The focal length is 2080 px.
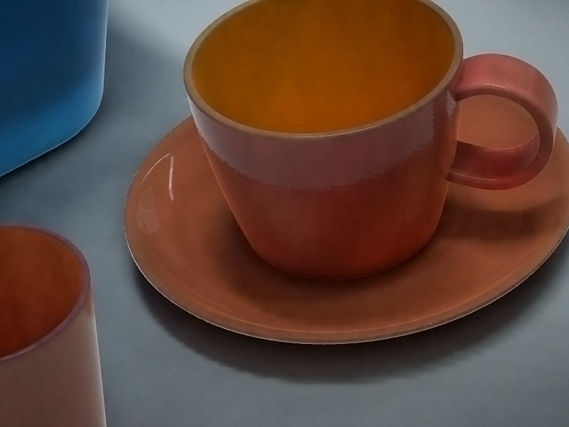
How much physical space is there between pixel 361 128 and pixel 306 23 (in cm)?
5.5

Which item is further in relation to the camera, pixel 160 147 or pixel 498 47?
pixel 498 47

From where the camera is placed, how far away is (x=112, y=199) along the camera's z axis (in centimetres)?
47.6

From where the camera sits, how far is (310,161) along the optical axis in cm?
40.9

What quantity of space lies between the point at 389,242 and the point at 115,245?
0.223 feet

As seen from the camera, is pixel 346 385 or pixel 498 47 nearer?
pixel 346 385

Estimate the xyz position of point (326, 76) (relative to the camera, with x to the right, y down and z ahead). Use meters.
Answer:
(0.009, -0.030, 0.460)

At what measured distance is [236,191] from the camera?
0.43 m

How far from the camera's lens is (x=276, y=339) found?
0.42m

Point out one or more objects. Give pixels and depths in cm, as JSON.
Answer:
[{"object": "orange cup", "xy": [278, 122], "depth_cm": 46.1}]

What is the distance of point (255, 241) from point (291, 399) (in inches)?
1.54

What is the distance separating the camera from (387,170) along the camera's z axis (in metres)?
0.41

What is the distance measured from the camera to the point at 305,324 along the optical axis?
1.398 feet

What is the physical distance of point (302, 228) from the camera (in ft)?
1.39

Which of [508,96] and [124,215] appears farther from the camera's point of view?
[124,215]

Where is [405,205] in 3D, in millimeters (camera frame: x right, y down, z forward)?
(25, -2, 424)

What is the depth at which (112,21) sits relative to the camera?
53.7 centimetres

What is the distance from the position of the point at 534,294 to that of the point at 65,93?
12.3cm
